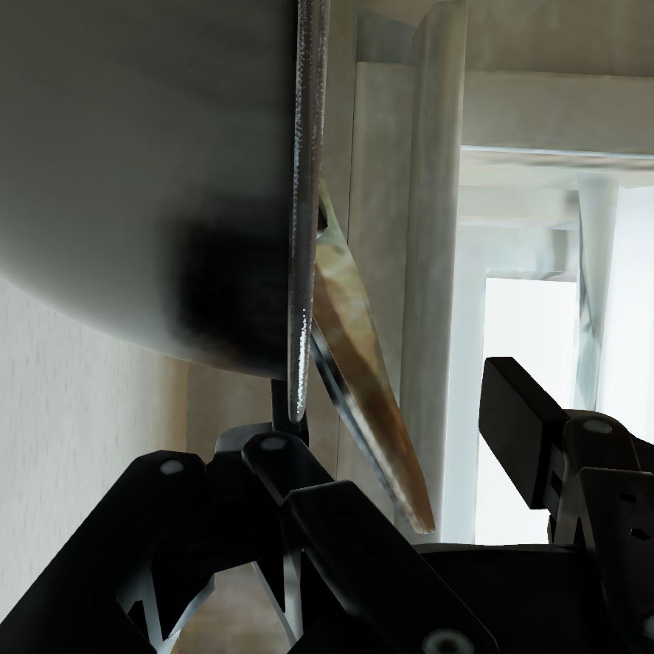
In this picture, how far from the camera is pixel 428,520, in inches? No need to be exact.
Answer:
7
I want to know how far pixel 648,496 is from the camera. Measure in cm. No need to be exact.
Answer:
10
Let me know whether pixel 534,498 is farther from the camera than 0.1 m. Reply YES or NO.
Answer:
YES.
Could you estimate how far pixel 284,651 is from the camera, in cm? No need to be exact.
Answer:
46
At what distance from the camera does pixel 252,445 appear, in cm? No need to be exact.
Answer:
12
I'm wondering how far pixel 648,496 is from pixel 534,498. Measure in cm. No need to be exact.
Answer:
4
